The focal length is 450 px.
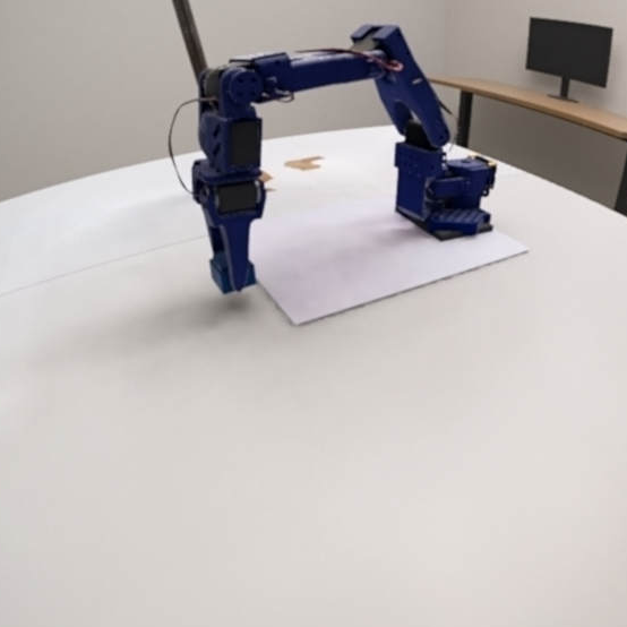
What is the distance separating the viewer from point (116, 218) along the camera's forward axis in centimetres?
56.9

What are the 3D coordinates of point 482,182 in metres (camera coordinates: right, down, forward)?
(0.203, -0.157, 0.496)

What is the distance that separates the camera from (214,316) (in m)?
0.38

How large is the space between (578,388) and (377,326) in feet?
0.55

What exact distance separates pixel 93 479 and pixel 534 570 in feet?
0.84

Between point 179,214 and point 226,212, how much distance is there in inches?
10.82

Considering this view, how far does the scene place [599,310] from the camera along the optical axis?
371mm

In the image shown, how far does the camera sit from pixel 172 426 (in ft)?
0.91

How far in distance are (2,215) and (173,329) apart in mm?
528

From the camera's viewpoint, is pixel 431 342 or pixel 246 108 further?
pixel 431 342

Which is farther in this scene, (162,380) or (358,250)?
(358,250)

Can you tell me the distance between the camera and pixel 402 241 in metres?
0.48

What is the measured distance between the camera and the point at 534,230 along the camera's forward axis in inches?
20.41

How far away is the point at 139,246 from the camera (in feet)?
1.62

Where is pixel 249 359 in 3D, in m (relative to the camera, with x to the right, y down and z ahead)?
(-0.048, 0.034, 0.330)

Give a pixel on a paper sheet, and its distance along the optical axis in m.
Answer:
(360, 254), 0.458 m

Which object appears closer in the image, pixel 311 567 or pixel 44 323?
pixel 311 567

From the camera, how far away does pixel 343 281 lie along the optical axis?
414 millimetres
